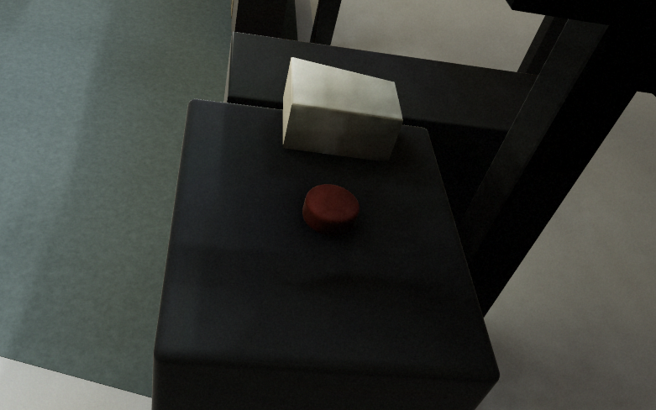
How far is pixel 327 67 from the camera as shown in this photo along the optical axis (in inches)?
24.61

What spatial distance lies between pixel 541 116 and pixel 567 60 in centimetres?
4.6

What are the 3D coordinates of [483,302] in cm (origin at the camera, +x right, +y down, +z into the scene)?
(15.6, 9.8, 63.3)

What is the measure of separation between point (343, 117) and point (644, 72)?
0.24 m

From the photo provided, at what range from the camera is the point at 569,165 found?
510 millimetres

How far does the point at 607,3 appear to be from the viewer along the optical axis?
38.6cm

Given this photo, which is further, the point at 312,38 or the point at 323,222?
the point at 312,38

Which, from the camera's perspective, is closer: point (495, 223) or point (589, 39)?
point (589, 39)

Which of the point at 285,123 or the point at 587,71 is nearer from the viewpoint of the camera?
the point at 587,71

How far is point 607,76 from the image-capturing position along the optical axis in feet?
1.49

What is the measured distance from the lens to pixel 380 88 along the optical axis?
61.7 cm

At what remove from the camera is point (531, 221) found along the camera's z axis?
55.4cm

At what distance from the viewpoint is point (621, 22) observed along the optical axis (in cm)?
39.5

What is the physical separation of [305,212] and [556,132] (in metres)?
0.21

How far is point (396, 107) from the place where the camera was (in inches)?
23.62

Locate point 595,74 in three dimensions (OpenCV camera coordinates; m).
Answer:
(0.187, -0.091, 0.451)
